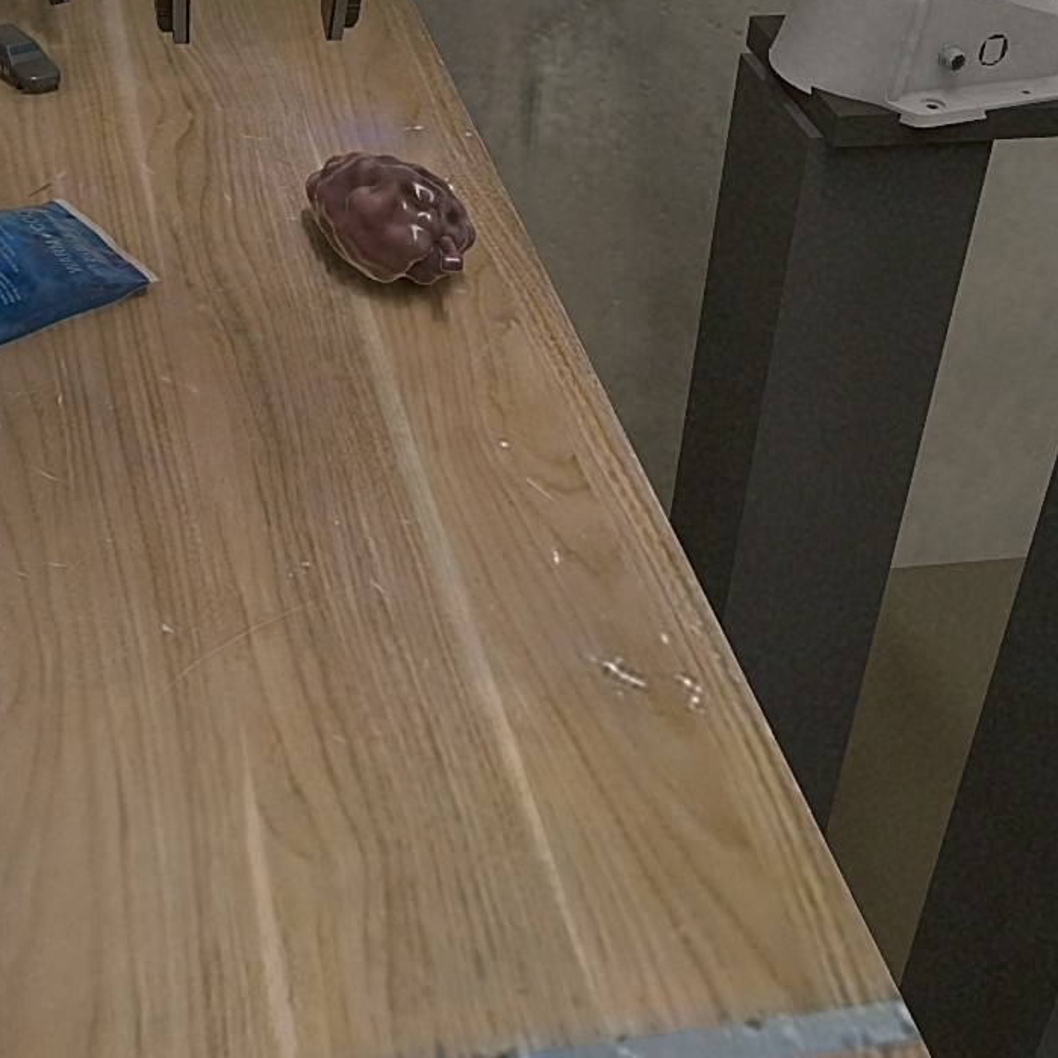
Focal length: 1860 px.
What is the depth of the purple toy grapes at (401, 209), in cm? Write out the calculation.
Real size ≈ 7.2 cm
Edge pixels: (340, 255), (443, 178)
Size in pixels = √((443 - 340)² + (255 - 178)²) = 129 px
Distance = focal length × real size / size in pixels = 1860 × 7.2 / 129 = 103.8 cm
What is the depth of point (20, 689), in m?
0.759
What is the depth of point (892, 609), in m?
2.236
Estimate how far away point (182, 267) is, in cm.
104.4
